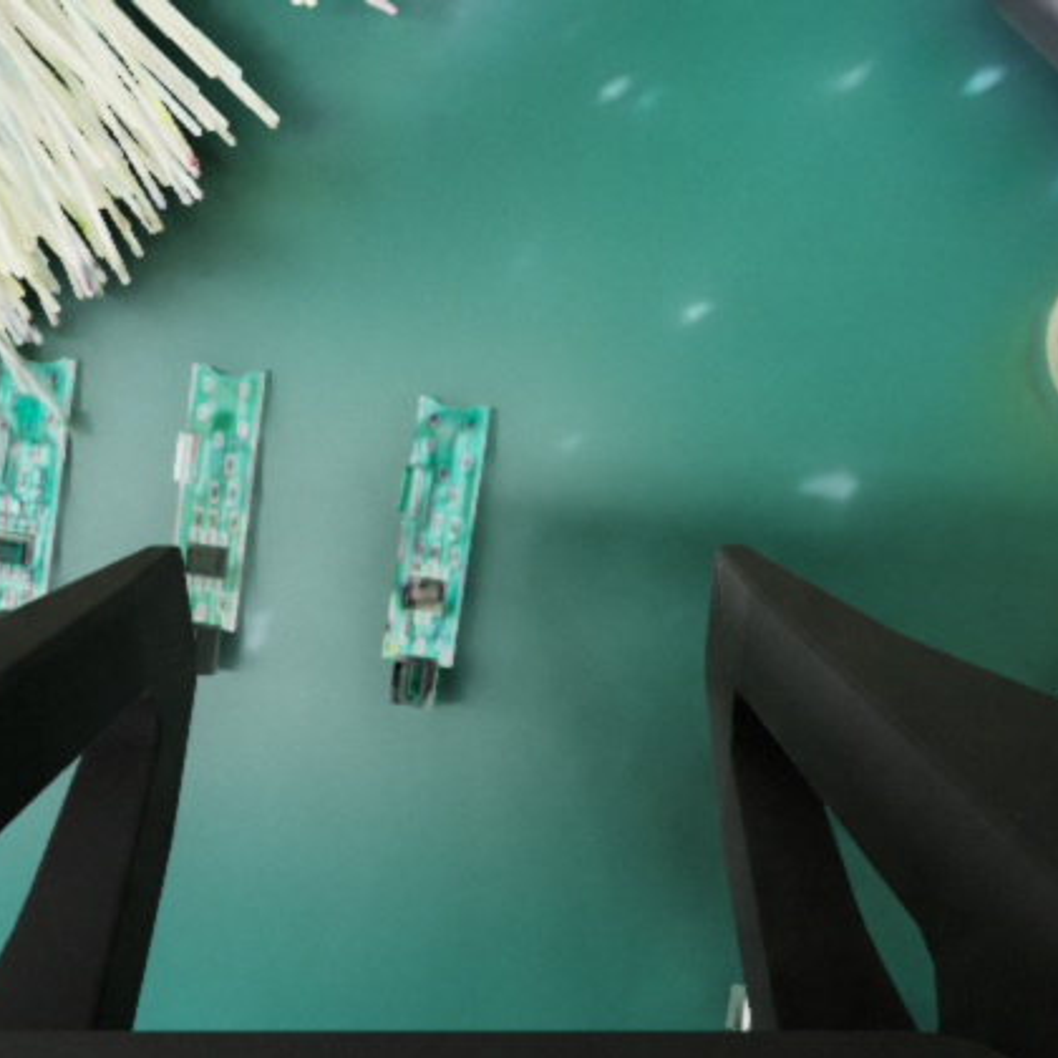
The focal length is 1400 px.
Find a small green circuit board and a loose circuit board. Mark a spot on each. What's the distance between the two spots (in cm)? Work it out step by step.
Small green circuit board: pixel (202, 545), depth ~ 16.6 cm
Loose circuit board: pixel (414, 625), depth ~ 16.7 cm
Offset in the image plane ~ 2.7 cm
Depth offset = 16.7 - 16.6 = 0.1 cm
Total distance = sqrt(offset in the image plane**2 + depth offset**2) = sqrt(2.7**2 + 0.1**2) = 2.7 cm
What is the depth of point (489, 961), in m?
0.173
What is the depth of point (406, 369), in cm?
16.6
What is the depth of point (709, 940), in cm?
17.2
